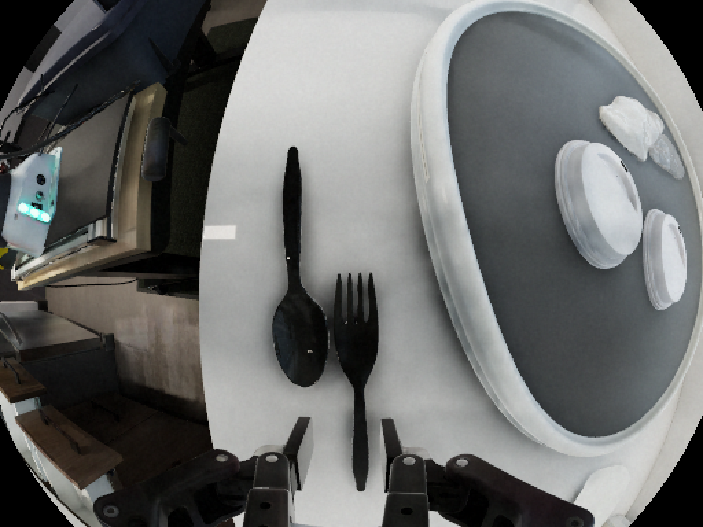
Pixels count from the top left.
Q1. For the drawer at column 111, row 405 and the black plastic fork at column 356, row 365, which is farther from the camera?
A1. the drawer

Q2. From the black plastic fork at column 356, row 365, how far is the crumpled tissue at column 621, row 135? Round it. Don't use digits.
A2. twenty-eight centimetres

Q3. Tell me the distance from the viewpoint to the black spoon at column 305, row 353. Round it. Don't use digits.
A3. fourteen centimetres

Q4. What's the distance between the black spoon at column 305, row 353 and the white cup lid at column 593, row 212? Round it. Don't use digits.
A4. eighteen centimetres

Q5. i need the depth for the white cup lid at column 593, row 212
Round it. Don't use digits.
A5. ten centimetres

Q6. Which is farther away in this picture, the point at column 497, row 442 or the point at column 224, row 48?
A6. the point at column 224, row 48

